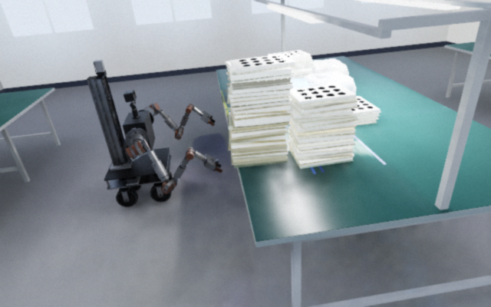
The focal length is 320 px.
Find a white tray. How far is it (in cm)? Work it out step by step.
Location: (332, 97)
Endpoints: (291, 98), (350, 91)
Size in the image = √((350 − 291)² + (98 − 91)²) = 59 px
Real size ≈ 33.2 cm
Distance = focal length × real size ÷ size in the image = 320 × 33.2 ÷ 59 = 180.1 cm
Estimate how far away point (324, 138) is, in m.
1.842
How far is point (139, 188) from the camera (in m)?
3.204
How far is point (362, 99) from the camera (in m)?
2.575
